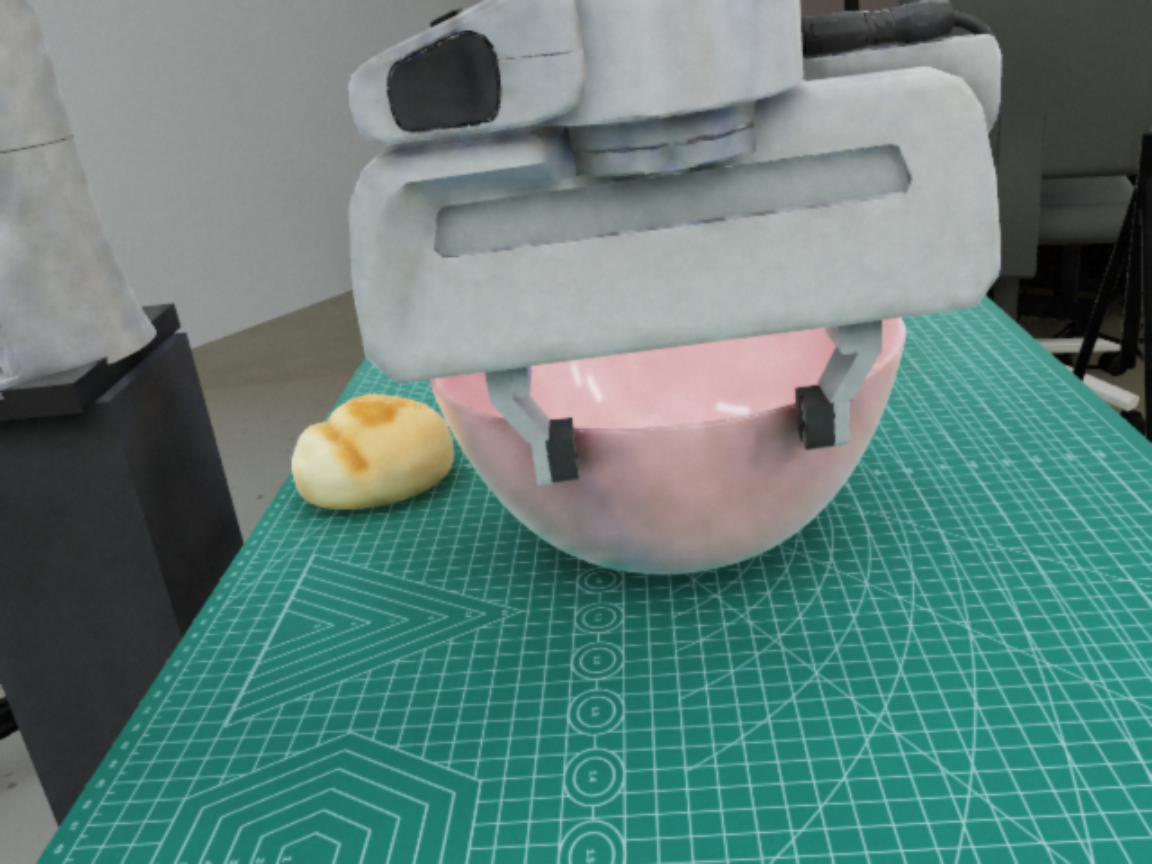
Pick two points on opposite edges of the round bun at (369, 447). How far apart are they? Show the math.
True size ≈ 5.9 cm
Opposite edges: (357, 398), (384, 505)
Apparent size = sqrt((384 - 357)^2 + (505 - 398)^2) = 110 px
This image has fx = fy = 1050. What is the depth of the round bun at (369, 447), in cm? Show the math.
Distance from the camera = focal length * true size / apparent size = 1050 * 5.9 / 110 = 56.3 cm
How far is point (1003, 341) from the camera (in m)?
0.663
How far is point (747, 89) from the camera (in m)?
0.282
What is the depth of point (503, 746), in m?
0.365
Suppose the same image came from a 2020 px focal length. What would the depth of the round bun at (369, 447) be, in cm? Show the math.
Distance from the camera = focal length * true size / apparent size = 2020 * 5.9 / 110 = 108.3 cm
